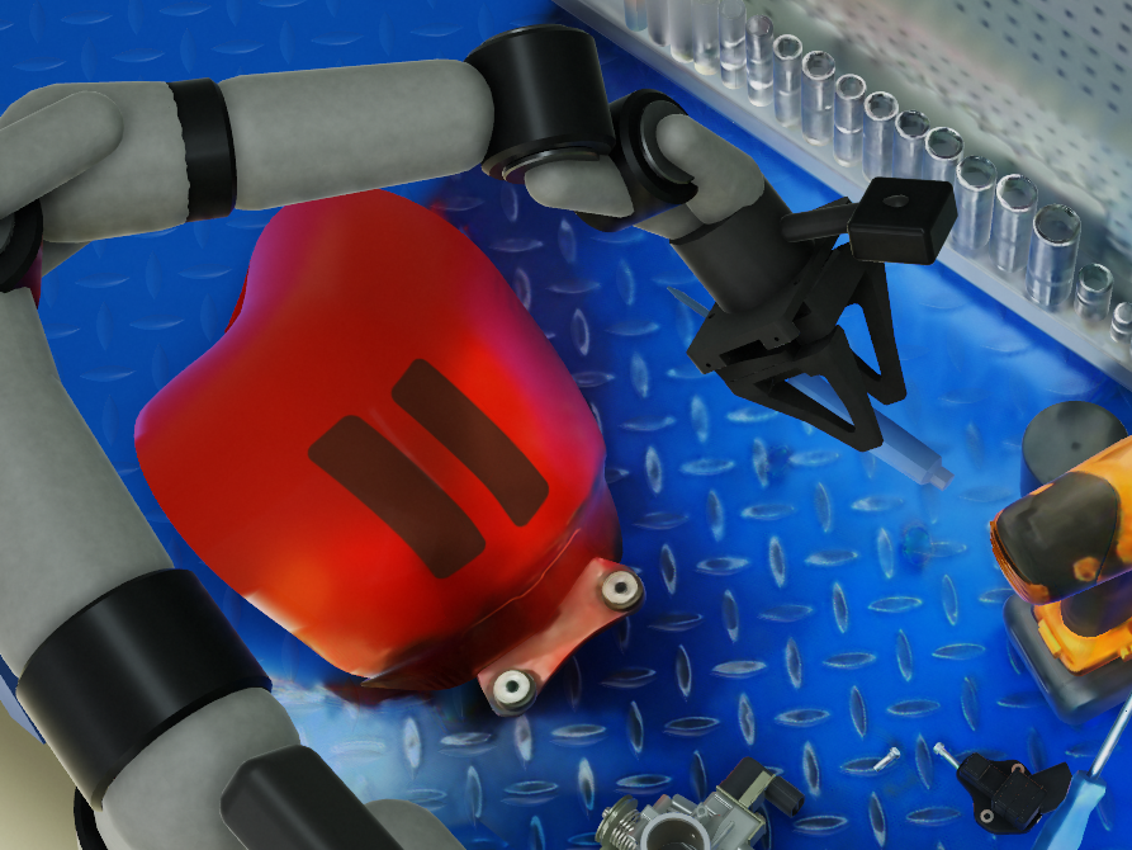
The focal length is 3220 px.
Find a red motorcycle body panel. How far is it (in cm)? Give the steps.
Pixel: (469, 538)
Opposite edges: (240, 291), (569, 660)
Span in pixels = sqrt((569 - 240)^2 + (660 - 291)^2) = 494 px
Physical span ≈ 28.1 cm
Depth = focal length * physical span / span in pixels = 3220 * 28.1 / 494 = 183.2 cm
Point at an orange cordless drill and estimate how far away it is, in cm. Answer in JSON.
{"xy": [1122, 553], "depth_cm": 159.8}
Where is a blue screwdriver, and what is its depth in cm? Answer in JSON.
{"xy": [1080, 802], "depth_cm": 152.7}
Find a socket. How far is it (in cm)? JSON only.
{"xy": [1097, 278], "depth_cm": 184.5}
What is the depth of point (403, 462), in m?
1.684
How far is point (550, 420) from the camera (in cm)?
175.5
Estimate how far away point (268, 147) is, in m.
1.440
